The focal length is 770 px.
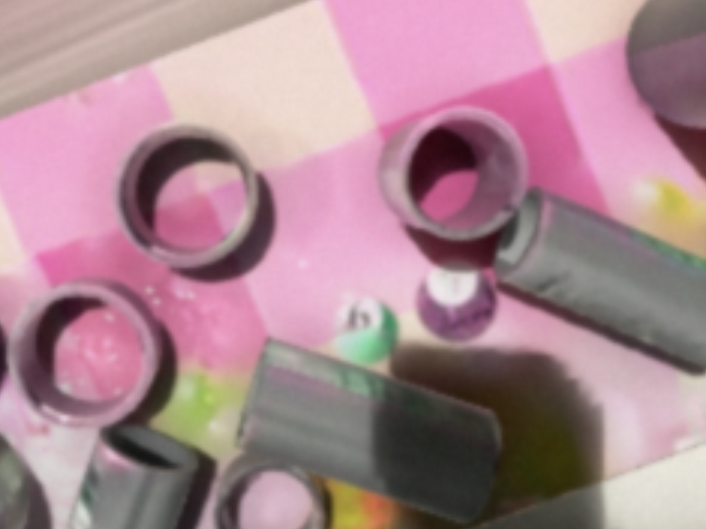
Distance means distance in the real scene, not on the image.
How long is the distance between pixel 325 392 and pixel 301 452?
0.038ft

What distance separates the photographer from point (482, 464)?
0.473 feet

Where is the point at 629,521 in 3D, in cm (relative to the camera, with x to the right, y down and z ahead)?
(5.6, 5.3, 17.2)

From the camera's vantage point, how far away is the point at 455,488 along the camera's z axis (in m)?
0.144

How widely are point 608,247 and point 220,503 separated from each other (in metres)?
0.087

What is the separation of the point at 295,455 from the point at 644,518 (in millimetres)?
78

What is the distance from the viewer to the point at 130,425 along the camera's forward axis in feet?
0.506

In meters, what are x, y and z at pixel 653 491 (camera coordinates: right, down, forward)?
(0.061, 0.046, 0.172)

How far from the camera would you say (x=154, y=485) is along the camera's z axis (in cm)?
13.9

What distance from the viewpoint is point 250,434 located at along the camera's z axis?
0.139 metres

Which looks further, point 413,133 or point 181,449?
point 181,449

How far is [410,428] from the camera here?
0.468ft

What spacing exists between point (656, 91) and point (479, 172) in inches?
1.43

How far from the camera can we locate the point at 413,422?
0.470 feet

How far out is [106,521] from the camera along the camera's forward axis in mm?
139

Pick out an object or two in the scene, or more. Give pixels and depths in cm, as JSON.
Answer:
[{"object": "pipe ring", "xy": [190, 259], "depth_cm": 14.2}, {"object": "gray pipe offcut", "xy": [671, 287], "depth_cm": 14.7}]
